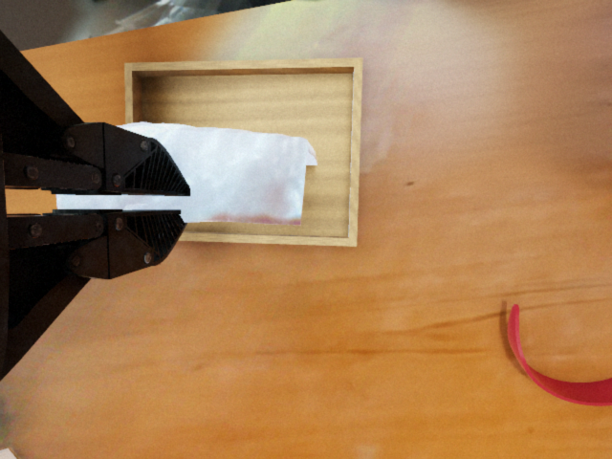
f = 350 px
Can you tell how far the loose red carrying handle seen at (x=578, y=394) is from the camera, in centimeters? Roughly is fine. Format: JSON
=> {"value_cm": 34}
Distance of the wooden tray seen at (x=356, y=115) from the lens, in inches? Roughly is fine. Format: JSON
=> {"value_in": 13}
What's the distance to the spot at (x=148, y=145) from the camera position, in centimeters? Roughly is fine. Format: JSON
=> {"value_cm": 15}
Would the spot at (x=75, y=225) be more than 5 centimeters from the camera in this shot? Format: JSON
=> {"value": true}
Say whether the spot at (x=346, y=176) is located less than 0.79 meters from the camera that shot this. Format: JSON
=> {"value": true}
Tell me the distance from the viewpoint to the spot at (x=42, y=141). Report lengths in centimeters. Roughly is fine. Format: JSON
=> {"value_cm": 10}
